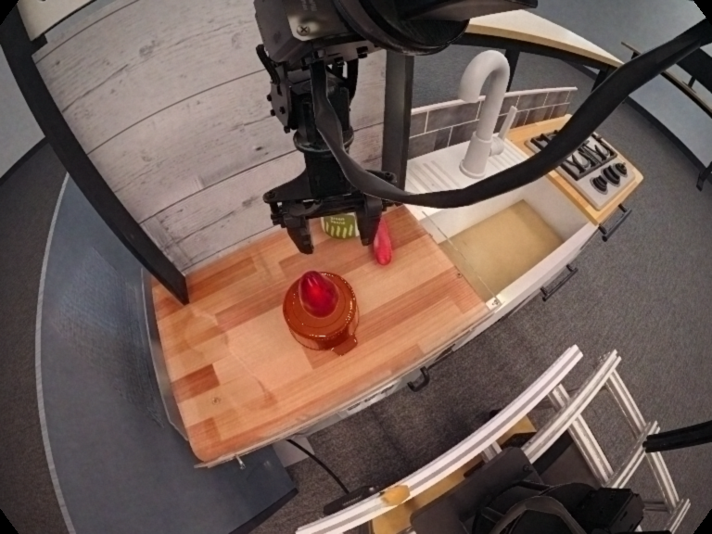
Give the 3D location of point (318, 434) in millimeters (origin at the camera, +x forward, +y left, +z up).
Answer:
(712, 102, -454)

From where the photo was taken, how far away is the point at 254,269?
374 mm

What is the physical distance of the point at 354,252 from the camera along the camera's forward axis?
1.258ft

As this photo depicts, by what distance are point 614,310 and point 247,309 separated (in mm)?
1276

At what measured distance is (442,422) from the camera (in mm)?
719

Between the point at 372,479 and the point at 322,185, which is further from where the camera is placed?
the point at 372,479

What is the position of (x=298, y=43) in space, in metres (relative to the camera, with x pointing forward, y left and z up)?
(0.064, 0.016, 0.061)

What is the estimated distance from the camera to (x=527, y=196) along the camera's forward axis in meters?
0.553

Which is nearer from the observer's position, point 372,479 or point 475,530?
point 475,530

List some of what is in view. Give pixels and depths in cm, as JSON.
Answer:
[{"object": "tap lever", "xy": [505, 127], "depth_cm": 41.4}, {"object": "tap spout", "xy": [479, 67], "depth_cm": 26.8}]

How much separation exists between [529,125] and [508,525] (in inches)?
29.36

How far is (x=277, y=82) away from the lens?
0.122 metres

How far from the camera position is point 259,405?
28.4 centimetres

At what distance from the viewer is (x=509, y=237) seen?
0.514 metres

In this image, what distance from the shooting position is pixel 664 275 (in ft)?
3.022

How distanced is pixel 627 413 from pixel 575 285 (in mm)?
811

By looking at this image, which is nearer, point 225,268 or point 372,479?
point 225,268

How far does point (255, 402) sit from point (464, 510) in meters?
0.244
